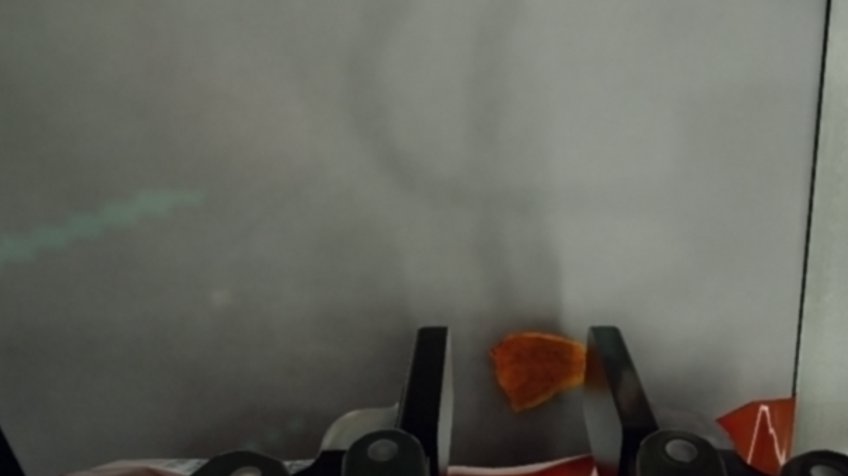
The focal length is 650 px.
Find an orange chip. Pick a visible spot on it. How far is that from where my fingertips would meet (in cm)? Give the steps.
Where the fingertips would meet: at (516, 365), depth ≈ 14.0 cm
Orange chip: at (551, 369), depth ≈ 15.7 cm
Ahead = object depth - fingertip depth = 15.7 - 14.0 = 1.7 cm
Right of the fingertips ≈ 0.9 cm
Down from the fingertips ≈ 0.4 cm
Total distance = sqrt(ahead^2 + right^2 + down^2) = sqrt(1.7^2 + 0.9^2 + 0.4^2) = 2.0 cm
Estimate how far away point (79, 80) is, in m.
0.133
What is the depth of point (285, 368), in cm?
16.0
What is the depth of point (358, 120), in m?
0.135
